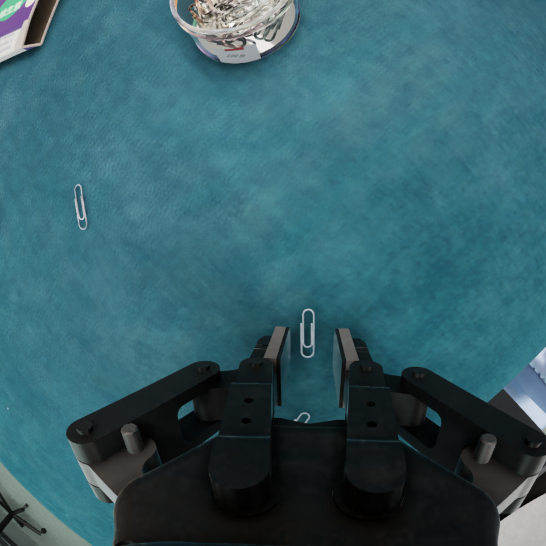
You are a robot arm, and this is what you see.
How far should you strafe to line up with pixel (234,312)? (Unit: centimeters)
4.1 cm left
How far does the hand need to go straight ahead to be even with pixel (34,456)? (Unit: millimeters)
19 mm
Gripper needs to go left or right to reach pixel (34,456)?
Left
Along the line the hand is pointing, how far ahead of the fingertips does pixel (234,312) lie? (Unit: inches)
0.7 in
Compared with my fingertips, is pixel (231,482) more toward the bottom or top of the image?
Bottom
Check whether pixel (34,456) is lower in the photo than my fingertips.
Yes
